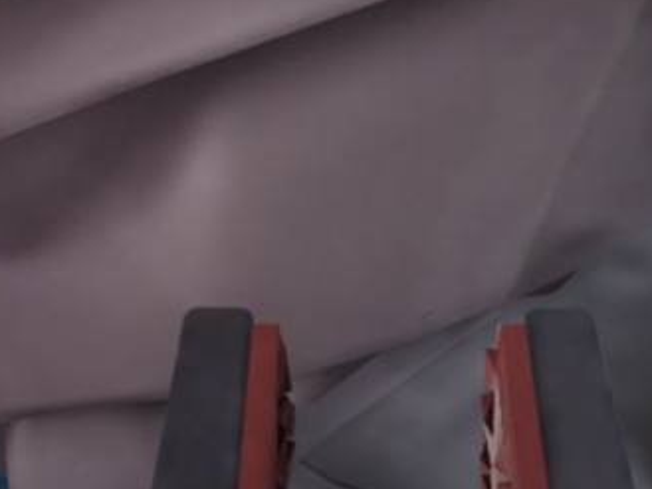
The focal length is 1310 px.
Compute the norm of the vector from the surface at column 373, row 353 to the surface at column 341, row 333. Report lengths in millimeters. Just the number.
6
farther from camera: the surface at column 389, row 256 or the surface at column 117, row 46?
surface at column 389, row 256
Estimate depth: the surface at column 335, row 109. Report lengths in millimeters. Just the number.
147
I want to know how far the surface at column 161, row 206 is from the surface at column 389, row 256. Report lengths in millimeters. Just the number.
28
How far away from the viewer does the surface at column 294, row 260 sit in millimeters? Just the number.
157
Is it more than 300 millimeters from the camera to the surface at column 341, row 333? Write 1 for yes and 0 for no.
0
